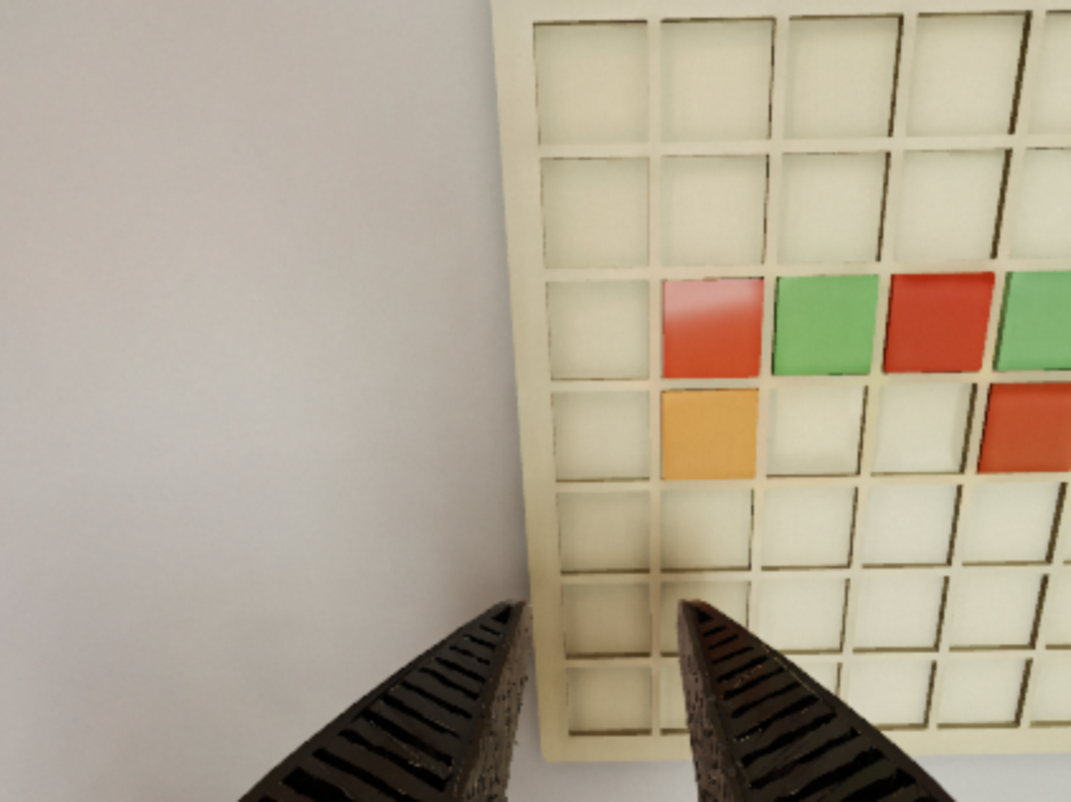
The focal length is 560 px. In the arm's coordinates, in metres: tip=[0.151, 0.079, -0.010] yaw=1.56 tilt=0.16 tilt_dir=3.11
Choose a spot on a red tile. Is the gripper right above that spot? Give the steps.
Red tile: at (914, 326)
Going straight down, the gripper lands at: (606, 494)
Offset right in the picture ≈ 0.079 m
Offset up in the picture ≈ 0.049 m
Picture right, in the arm's axes = (cos(yaw), sin(yaw)) = (cos(1.56), sin(1.56)) = (0.011, 1.000)
Picture up, in the arm's axes = (-sin(yaw), cos(yaw)) = (-1.000, 0.011)
Move = offset right · picture right + offset up · picture up = 0.079 · (0.011, 1.000) + 0.049 · (-1.000, 0.011) = (-0.048, 0.080) m
Target = tip + move = (0.151, 0.079) + (-0.048, 0.080) = (0.103, 0.159) m
Length of the move = √((-0.048)² + 0.080²) = 0.093 m
Lined up (within 0.02 m)? 0.093 ≥ 0.02, so no
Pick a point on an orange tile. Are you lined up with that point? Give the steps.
Orange tile: at (704, 432)
Going straight down, the gripper lands at: (606, 494)
Offset right in the picture ≈ 0.027 m
Offset up in the picture ≈ 0.020 m
Picture right, in the arm's axes = (cos(yaw), sin(yaw)) = (cos(1.56), sin(1.56)) = (0.011, 1.000)
Picture up, in the arm's axes = (-sin(yaw), cos(yaw)) = (-1.000, 0.011)
Move = offset right · picture right + offset up · picture up = 0.027 · (0.011, 1.000) + 0.020 · (-1.000, 0.011) = (-0.020, 0.027) m
Target = tip + move = (0.151, 0.079) + (-0.020, 0.027) = (0.131, 0.106) m
Length of the move = √((-0.020)² + 0.027²) = 0.034 m
Lined up (within 0.02 m)? 0.034 ≥ 0.02, so no
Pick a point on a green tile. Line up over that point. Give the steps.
Green tile: at (1029, 341)
Going straight down, the gripper lands at: (606, 494)
Offset right in the picture ≈ 0.110 m
Offset up in the picture ≈ 0.045 m
Picture right, in the arm's axes = (cos(yaw), sin(yaw)) = (cos(1.56), sin(1.56)) = (0.011, 1.000)
Picture up, in the arm's axes = (-sin(yaw), cos(yaw)) = (-1.000, 0.011)
Move = offset right · picture right + offset up · picture up = 0.110 · (0.011, 1.000) + 0.045 · (-1.000, 0.011) = (-0.044, 0.110) m
Target = tip + move = (0.151, 0.079) + (-0.044, 0.110) = (0.107, 0.189) m
Length of the move = √((-0.044)² + 0.110²) = 0.118 m
Lined up to begin with (within 0.02 m)? 0.118 ≥ 0.02, so no
